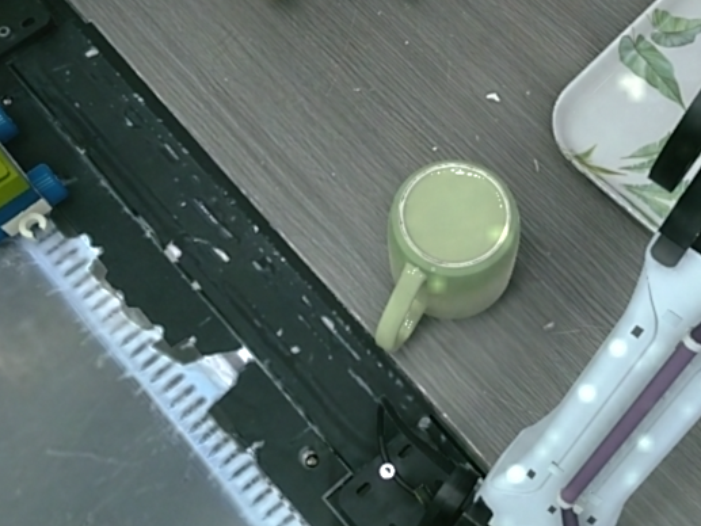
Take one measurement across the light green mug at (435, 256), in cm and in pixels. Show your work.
Actual span ≈ 8.2 cm
Edge pixels: (389, 252), (513, 265)
Span in the image = √((513 - 389)² + (265 - 252)²) = 125 px
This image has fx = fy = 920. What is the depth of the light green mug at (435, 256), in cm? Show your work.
Distance = focal length × actual span / span in the image = 920 × 8.2 / 125 = 60.4 cm
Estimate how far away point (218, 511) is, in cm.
58.8
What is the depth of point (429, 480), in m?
0.593
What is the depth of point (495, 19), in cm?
73.7
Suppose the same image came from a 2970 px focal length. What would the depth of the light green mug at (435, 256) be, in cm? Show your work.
Distance = focal length × actual span / span in the image = 2970 × 8.2 / 125 = 194.8 cm
